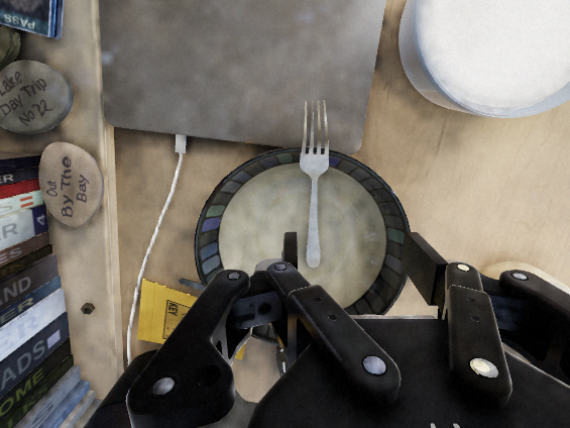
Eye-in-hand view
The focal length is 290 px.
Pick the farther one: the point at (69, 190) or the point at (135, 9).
point at (69, 190)
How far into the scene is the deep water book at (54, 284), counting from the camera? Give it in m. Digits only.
0.339
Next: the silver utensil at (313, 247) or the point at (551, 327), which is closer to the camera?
point at (551, 327)
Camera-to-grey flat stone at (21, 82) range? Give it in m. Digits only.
0.268
